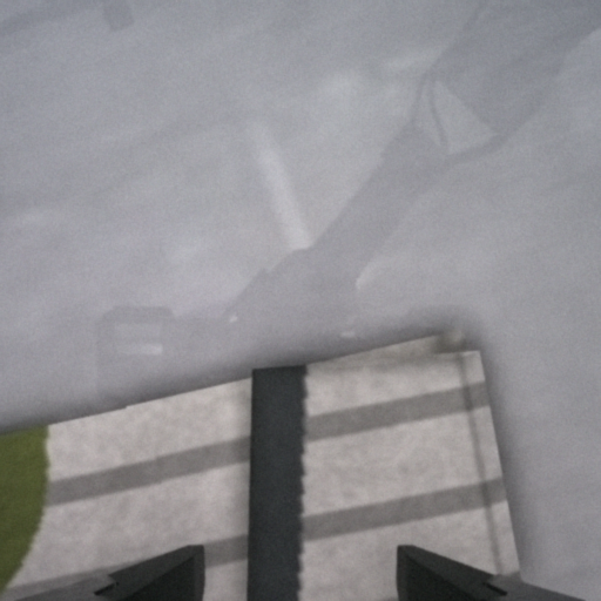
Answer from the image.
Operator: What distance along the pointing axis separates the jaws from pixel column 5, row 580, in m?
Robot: Pixel column 5, row 580 is 0.031 meters ahead.
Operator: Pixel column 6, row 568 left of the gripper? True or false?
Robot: true
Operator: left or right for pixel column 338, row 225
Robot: Should be right.
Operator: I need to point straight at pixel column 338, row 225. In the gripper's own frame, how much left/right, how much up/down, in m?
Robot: It's 0.010 meters right and 0.071 meters up.
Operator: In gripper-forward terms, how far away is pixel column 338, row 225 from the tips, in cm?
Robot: Still 4.7 centimeters.
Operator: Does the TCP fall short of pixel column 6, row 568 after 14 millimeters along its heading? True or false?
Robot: true
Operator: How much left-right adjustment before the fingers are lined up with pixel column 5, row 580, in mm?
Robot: Maybe 80 millimeters left.
